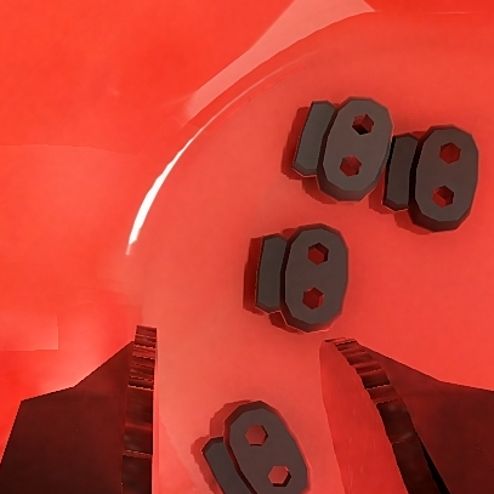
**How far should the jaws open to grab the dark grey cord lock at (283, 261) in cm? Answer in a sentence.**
The breadth of the dark grey cord lock at (283, 261) is about 1.9 cm.

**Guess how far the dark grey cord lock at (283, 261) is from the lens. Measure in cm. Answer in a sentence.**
The dark grey cord lock at (283, 261) sits 19.3 cm from the camera.

